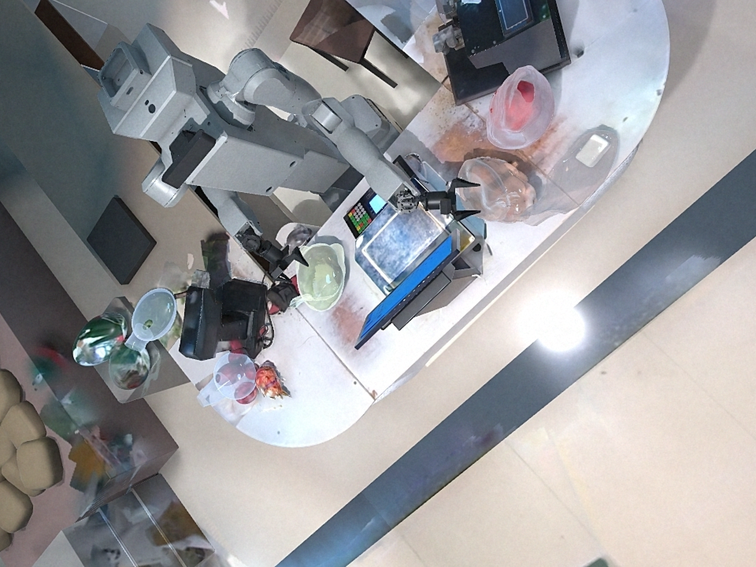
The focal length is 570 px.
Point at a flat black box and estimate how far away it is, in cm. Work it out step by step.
Position in the image: (120, 253)
Edges: (100, 216), (141, 266)
Size in pixels = √((141 - 100)² + (266 - 216)²) = 65 px
Physical size ≈ 32.6 cm
Distance from the camera = focal length × physical size / size in pixels = 570 × 32.6 / 65 = 285.9 cm
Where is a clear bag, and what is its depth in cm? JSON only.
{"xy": [579, 182], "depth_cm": 165.3}
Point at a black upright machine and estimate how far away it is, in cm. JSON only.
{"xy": [216, 331], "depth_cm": 217.5}
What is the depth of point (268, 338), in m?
2.38
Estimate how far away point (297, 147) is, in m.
1.87
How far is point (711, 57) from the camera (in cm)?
227.9
